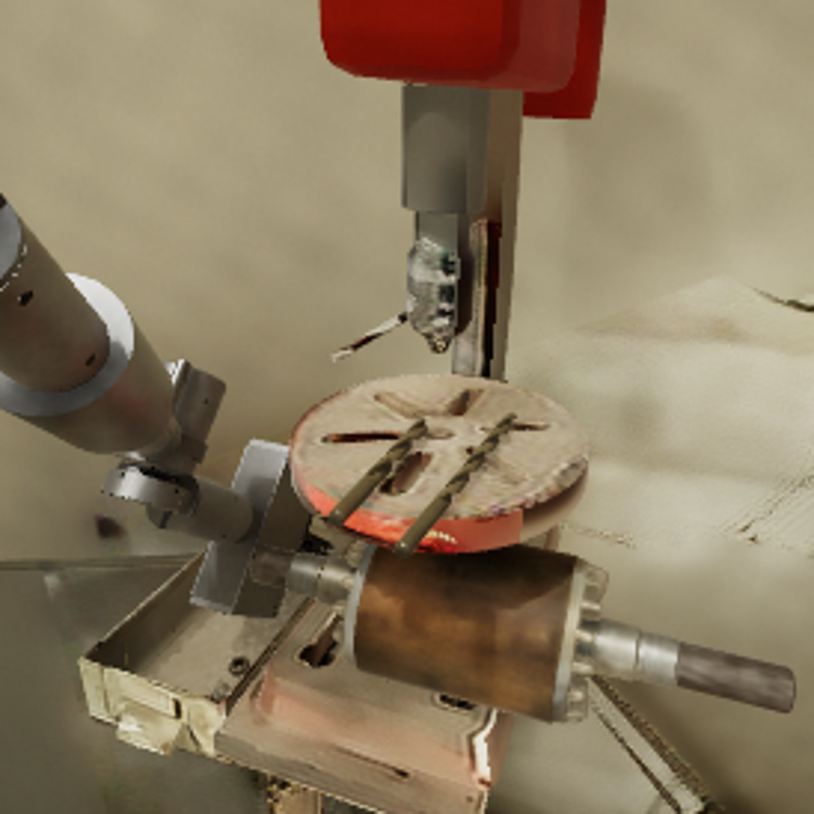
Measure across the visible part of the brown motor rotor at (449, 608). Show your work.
Real span ≈ 37.2 cm
Endpoints: (253, 555), (792, 702)
Span in pixels = √((792 − 253)² + (702 − 555)²) = 559 px
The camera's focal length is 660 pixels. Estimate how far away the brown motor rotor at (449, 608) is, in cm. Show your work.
Distance = focal length × real span ÷ span in pixels = 660 × 37.2 ÷ 559 = 43.9 cm
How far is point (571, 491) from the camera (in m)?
0.398
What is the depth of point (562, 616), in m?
0.400
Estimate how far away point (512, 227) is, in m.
0.518
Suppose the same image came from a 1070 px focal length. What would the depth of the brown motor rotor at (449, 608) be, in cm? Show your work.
Distance = focal length × real span ÷ span in pixels = 1070 × 37.2 ÷ 559 = 71.2 cm
